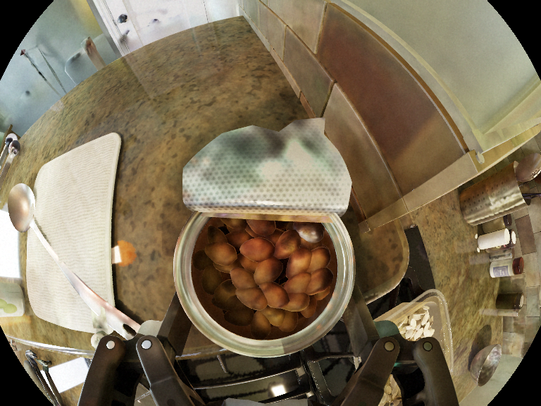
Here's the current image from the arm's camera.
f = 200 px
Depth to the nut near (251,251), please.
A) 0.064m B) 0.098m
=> B)
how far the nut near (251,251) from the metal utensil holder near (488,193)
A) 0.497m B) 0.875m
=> A)
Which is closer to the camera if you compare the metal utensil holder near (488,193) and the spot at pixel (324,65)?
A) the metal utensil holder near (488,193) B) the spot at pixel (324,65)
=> B)
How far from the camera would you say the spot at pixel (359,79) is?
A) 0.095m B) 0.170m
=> A)
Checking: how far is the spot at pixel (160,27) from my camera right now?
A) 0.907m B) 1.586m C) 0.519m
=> A)
